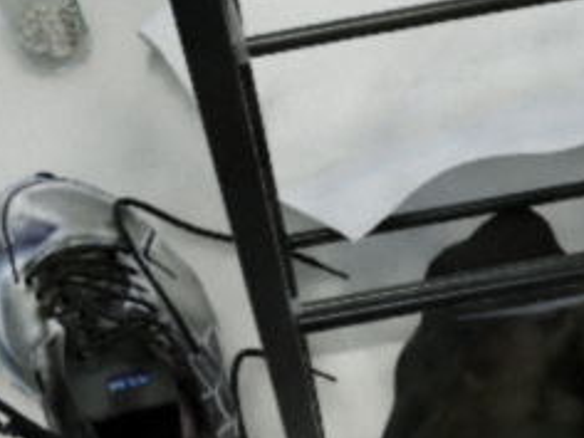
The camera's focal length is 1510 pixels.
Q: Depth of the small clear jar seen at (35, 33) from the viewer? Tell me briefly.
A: 908 mm.
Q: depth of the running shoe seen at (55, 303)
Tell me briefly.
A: About 735 mm.
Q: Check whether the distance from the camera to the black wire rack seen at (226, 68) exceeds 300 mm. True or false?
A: True.
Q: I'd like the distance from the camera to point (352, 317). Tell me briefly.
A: Around 613 mm.
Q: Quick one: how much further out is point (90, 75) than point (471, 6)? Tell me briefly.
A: by 333 mm
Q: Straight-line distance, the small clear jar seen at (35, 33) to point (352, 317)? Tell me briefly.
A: approx 375 mm
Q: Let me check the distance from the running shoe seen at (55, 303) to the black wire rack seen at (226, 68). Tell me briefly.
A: I get 334 mm.
